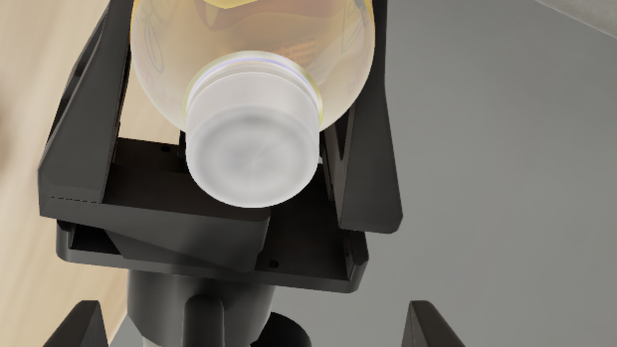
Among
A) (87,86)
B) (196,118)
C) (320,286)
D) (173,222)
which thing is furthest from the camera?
(320,286)

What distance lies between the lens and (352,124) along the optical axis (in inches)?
9.46

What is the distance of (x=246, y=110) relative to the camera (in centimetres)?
16.2

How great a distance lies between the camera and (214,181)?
173 mm

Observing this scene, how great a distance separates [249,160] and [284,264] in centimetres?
10.0

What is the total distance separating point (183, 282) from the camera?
0.881ft

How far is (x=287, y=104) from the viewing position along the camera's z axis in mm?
165

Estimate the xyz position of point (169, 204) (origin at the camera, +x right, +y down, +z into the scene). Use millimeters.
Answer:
(-43, 9, 243)

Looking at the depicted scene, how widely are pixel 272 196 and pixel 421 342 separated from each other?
67mm

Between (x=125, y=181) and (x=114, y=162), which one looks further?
(x=114, y=162)

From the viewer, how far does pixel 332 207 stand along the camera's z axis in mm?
295

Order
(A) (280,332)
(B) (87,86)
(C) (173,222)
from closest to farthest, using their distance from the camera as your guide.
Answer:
(B) (87,86), (C) (173,222), (A) (280,332)

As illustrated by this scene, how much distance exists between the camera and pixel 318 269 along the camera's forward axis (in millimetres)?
266

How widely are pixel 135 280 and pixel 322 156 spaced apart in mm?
81

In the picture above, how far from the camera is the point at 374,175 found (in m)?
0.244

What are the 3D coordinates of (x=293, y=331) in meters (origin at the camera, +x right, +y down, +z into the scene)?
(-0.007, 0.069, 0.348)

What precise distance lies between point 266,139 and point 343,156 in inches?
3.39

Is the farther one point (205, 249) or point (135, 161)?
point (135, 161)

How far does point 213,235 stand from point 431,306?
135mm

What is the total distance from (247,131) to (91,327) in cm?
6.1

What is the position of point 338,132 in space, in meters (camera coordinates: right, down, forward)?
(0.010, -0.014, 0.268)

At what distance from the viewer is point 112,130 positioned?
0.230 metres

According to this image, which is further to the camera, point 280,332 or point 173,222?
point 280,332
